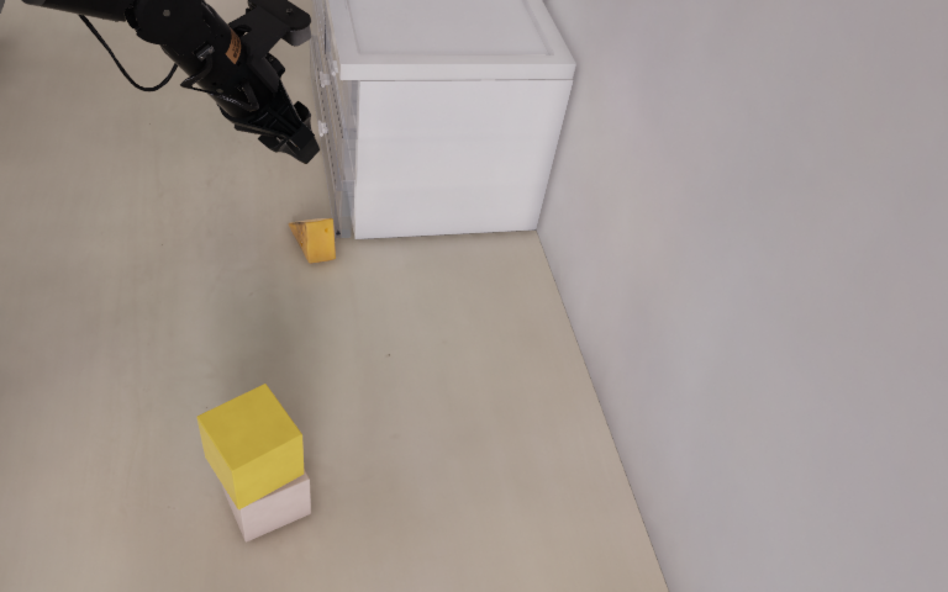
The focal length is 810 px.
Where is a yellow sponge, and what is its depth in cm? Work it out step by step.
Pixel: (319, 231)
Endpoints: (298, 243), (334, 238)
Size in pixels = sqrt((334 - 298)^2 + (243 - 238)^2) = 36 px
Real size ≈ 4.4 cm
Depth = focal length * real size / size in pixels = 810 * 4.4 / 36 = 99.0 cm
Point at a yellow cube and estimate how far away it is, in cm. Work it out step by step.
Pixel: (249, 429)
Endpoints: (228, 400), (277, 488)
Size in pixels = sqrt((277 - 228)^2 + (488 - 400)^2) = 101 px
Real size ≈ 8.3 cm
Depth = focal length * real size / size in pixels = 810 * 8.3 / 101 = 66.6 cm
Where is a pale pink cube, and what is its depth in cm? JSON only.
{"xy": [258, 517], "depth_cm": 67.1}
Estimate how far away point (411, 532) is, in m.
0.716
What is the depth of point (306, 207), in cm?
98.9
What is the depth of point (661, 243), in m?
0.686
